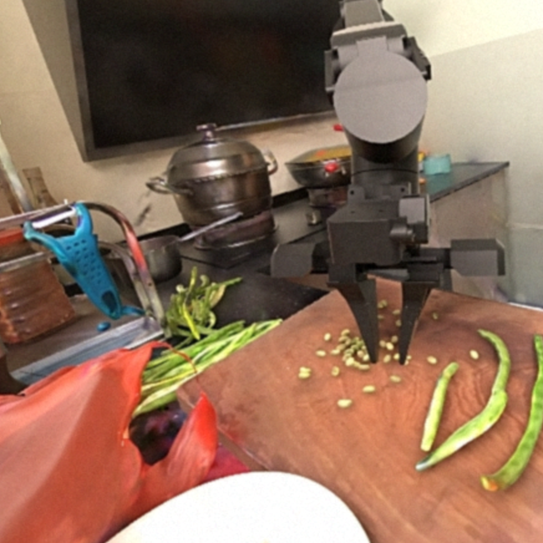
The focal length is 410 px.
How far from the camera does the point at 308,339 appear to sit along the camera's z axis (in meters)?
0.503

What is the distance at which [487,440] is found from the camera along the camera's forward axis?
0.280 meters

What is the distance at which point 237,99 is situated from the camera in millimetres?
1251

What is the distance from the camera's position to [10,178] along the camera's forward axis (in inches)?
24.13

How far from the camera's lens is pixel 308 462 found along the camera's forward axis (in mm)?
334

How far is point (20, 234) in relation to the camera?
775 mm

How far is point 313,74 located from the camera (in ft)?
4.307

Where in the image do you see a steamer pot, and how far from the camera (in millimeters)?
(253, 183), 1071 millimeters

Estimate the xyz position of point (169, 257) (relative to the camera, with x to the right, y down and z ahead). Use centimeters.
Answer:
(-17.1, -4.4, 96.0)

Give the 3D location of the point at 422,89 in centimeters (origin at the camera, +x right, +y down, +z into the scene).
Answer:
(9.5, -11.0, 21.6)

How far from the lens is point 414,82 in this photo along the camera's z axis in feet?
0.713

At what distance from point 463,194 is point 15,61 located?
4.221ft

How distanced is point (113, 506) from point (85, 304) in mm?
629

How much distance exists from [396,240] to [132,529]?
26.0 centimetres
